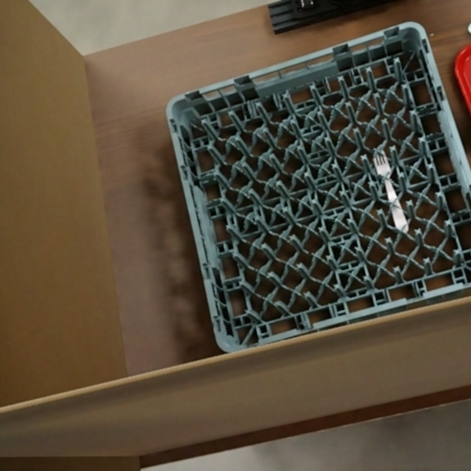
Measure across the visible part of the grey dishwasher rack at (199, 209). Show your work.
Real size ~ 50.1 cm
Opposite edges: (190, 218), (464, 153)
Size in pixels = sqrt((464 - 190)**2 + (218 - 153)**2) = 282 px
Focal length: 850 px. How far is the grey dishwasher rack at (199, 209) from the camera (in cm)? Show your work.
Depth = focal length * real size / size in pixels = 850 * 50.1 / 282 = 151.0 cm
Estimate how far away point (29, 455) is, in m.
1.121
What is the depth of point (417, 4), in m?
1.645
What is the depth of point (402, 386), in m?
1.227
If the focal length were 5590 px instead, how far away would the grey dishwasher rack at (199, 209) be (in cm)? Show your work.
Depth = focal length * real size / size in pixels = 5590 * 50.1 / 282 = 993.1 cm
